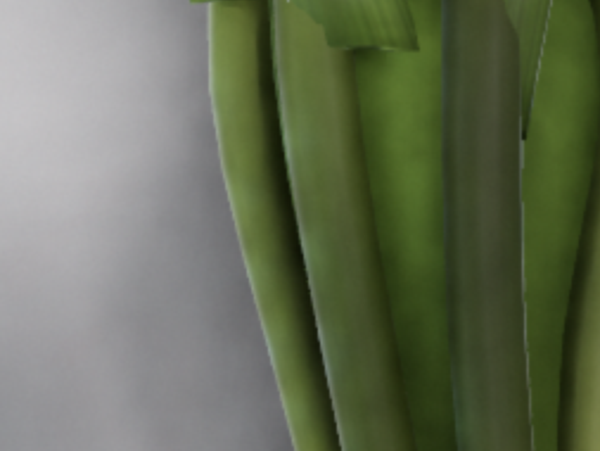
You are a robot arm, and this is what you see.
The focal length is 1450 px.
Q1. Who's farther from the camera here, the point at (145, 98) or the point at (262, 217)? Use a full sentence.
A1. Comparing the point at (145, 98) with the point at (262, 217), the object at greater depth is the point at (145, 98).

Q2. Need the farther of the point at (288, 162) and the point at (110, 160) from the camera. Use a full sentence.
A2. Depth comparison of the point at (288, 162) and the point at (110, 160): the farther is the point at (110, 160).

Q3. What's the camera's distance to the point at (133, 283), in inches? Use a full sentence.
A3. Relative to the camera, the point at (133, 283) sits at a depth of 5 inches.

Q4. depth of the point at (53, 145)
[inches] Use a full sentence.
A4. The distance from the camera to the point at (53, 145) comes out to 5 inches.

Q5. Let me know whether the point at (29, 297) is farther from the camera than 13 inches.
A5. nope

